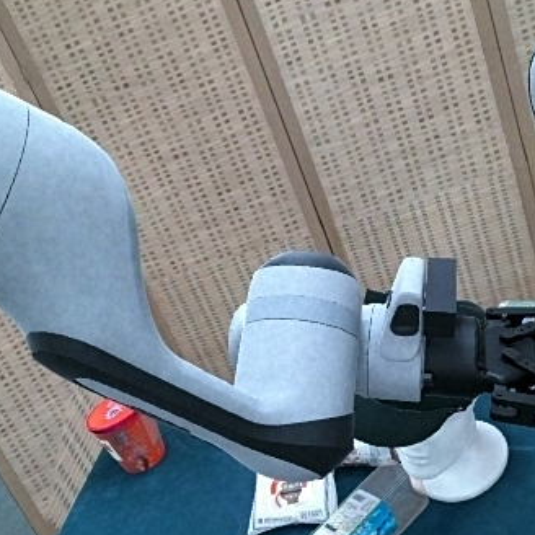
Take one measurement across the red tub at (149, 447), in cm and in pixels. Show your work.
Actual size ~ 9.0 cm
Edge pixels: (112, 455), (159, 434)
Apparent size = sqrt((159 - 112)**2 + (455 - 434)**2) = 51 px
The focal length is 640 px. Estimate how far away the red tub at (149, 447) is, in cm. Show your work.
Distance from the camera = focal length * actual size / apparent size = 640 * 9.0 / 51 = 112.9 cm
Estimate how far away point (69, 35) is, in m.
1.225
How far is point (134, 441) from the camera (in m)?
1.143
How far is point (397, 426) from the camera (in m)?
0.714
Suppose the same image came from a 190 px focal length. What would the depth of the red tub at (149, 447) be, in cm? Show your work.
Distance from the camera = focal length * actual size / apparent size = 190 * 9.0 / 51 = 33.5 cm
